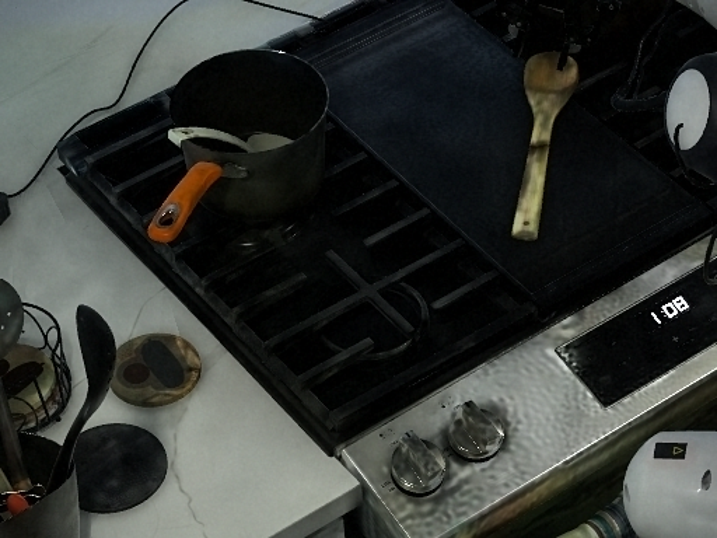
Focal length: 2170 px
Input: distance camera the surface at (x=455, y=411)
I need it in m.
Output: 2.2
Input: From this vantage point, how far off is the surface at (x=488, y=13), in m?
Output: 2.6
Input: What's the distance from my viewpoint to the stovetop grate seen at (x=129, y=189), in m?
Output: 2.4
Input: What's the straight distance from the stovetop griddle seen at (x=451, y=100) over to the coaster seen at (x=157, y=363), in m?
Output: 0.5
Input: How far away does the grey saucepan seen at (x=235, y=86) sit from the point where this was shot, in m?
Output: 2.4
